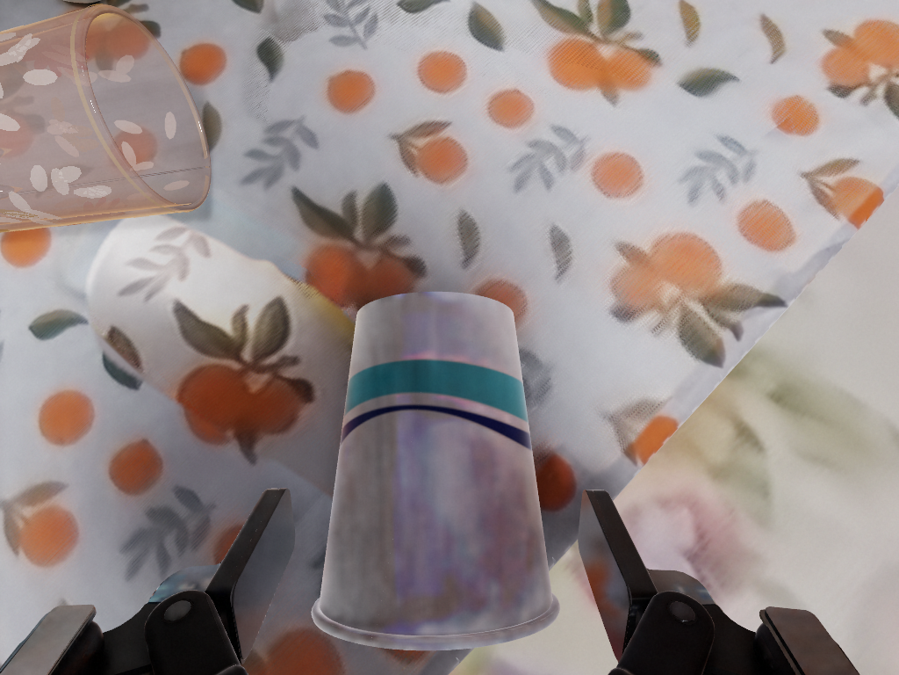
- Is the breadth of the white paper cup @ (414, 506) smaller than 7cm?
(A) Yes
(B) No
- (A)
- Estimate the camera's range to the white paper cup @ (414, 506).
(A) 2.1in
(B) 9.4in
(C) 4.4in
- (C)
